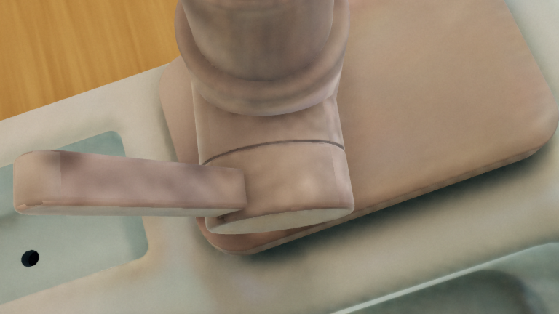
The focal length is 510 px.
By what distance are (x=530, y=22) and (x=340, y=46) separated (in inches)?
3.13

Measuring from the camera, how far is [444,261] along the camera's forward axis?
118 millimetres

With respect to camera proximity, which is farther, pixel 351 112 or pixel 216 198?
pixel 351 112

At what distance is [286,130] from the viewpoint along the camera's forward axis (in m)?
0.082

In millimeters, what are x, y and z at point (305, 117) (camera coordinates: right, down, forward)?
(4, -6, 83)

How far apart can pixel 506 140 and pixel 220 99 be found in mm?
71

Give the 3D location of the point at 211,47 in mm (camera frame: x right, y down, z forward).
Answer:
(-9, -15, 70)

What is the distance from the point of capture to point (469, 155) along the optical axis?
0.115 meters

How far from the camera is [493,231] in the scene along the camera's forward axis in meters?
0.119

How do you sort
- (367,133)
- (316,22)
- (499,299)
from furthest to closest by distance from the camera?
(499,299) → (367,133) → (316,22)

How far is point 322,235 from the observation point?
120 millimetres

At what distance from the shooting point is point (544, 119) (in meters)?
0.117

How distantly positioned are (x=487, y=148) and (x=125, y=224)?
0.108 m

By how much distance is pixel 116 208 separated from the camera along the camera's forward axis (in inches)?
2.54

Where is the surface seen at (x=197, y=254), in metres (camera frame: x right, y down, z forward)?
(-0.019, 0.023, 0.120)

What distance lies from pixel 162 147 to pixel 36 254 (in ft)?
0.359

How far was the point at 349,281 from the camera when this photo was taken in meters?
0.117

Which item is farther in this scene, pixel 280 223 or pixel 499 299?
pixel 499 299

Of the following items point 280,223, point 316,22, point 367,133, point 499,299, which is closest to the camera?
point 316,22

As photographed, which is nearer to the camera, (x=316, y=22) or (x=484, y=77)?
(x=316, y=22)

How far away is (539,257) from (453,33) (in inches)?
2.66

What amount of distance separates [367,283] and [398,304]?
60 mm

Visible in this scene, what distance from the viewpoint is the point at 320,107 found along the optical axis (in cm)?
8.6
